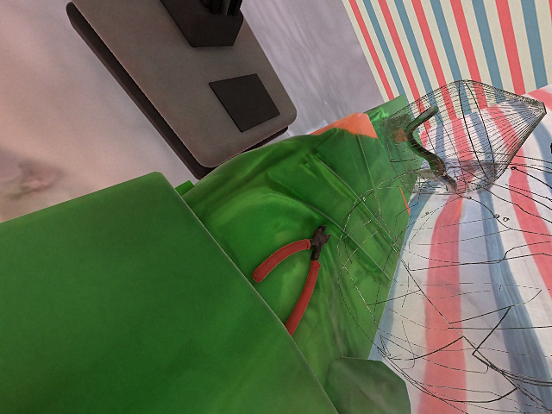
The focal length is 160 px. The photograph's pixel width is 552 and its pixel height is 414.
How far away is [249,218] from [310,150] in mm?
207

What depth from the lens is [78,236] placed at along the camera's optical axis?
10.1cm

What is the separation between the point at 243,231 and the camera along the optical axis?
0.22 meters

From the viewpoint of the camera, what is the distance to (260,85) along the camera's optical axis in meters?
0.55

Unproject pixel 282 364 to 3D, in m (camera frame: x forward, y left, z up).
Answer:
(0.166, -0.007, -0.160)

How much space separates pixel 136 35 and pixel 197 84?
136mm

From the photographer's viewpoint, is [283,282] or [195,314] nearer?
[195,314]

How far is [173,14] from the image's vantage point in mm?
402

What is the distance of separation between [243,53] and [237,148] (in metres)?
0.34

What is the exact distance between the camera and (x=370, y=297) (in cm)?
37.9

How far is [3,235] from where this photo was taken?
0.09 metres

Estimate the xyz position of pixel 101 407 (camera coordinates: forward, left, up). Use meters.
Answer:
(0.095, 0.102, -0.117)

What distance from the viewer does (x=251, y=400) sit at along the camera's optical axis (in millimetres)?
143

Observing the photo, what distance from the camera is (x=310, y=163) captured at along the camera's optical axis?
334 mm

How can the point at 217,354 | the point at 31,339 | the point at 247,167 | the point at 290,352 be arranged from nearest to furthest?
the point at 31,339 → the point at 217,354 → the point at 290,352 → the point at 247,167

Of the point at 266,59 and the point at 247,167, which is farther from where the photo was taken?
the point at 266,59

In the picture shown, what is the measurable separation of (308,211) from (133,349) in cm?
25.7
